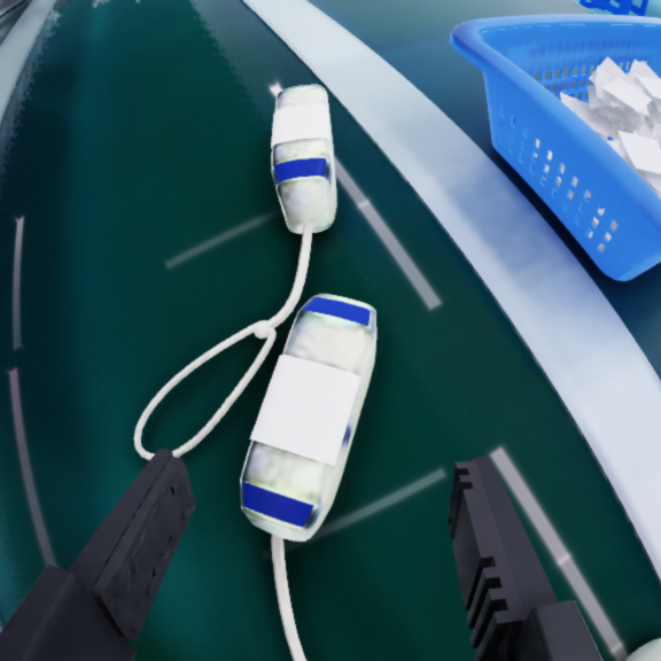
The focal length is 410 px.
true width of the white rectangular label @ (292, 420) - 28 millimeters.
